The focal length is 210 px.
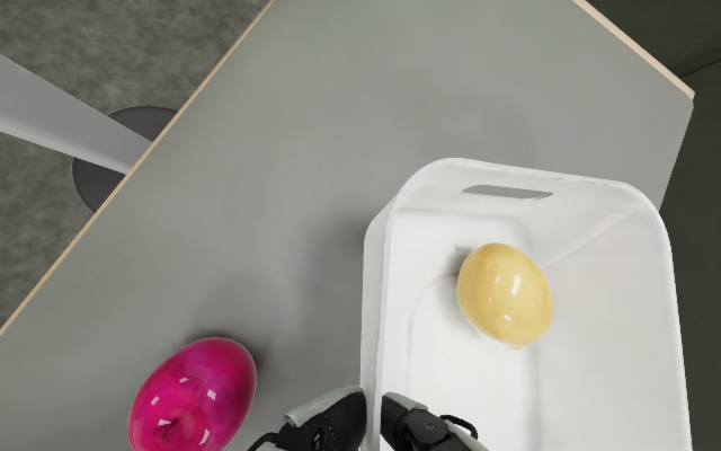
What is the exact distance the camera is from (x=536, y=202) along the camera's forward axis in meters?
0.168

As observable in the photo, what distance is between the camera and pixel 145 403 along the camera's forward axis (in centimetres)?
13.8

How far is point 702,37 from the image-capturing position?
51.2 cm

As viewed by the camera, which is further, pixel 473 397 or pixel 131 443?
pixel 473 397

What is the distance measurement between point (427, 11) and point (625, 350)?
0.403m

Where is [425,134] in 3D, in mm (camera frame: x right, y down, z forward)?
(80, -112, 260)

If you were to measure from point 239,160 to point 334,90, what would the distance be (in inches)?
5.21

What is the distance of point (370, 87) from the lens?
0.252 metres

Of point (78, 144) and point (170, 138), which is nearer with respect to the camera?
point (170, 138)

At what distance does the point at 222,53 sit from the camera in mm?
987

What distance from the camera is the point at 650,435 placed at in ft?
0.476

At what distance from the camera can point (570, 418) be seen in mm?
184

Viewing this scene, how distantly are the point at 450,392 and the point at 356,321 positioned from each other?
105mm

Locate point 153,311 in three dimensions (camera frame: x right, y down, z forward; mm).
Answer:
(-194, 81, 198)

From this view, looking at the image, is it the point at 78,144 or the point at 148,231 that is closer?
the point at 148,231

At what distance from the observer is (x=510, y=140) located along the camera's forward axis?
280 millimetres

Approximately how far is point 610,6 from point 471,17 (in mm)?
614
